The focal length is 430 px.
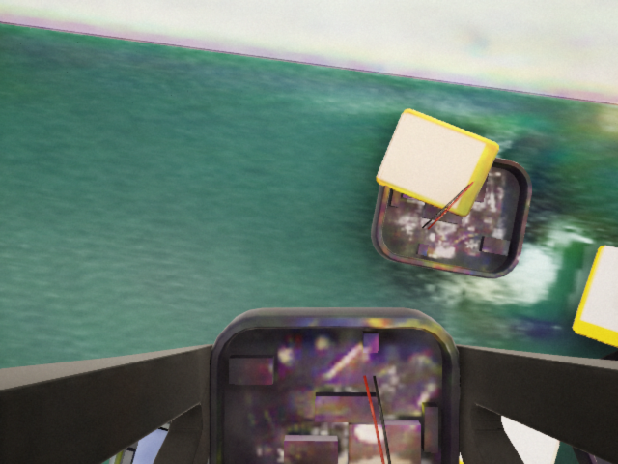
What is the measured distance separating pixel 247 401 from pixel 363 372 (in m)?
0.03

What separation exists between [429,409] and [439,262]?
7.1cm

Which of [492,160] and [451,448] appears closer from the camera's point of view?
[451,448]

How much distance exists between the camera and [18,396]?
0.110 ft

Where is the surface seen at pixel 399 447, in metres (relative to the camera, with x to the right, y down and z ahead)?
(0.018, 0.044, 0.088)

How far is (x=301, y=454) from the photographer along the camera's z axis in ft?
0.29

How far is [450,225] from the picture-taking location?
152 mm

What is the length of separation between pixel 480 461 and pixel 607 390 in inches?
1.52

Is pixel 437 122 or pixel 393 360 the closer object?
pixel 393 360

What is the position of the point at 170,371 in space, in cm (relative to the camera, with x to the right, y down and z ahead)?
(-2.1, 2.1, 6.4)

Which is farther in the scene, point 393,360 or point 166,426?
point 166,426

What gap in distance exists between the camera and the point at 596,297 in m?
0.15

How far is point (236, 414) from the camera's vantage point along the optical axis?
91mm

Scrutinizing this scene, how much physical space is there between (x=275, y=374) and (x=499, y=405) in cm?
4.3

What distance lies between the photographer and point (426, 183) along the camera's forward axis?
146mm

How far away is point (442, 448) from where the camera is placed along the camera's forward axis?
89mm

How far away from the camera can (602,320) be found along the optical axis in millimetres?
151
